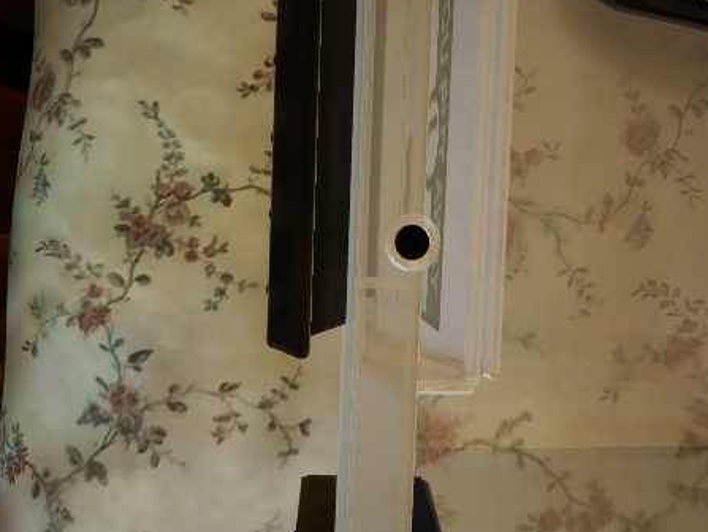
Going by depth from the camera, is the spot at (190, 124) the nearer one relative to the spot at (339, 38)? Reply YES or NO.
NO
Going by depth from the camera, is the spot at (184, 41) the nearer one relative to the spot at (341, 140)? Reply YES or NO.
NO
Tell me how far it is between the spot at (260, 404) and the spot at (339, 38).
Straight line: 305 mm.
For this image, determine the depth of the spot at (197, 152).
373 mm from the camera.
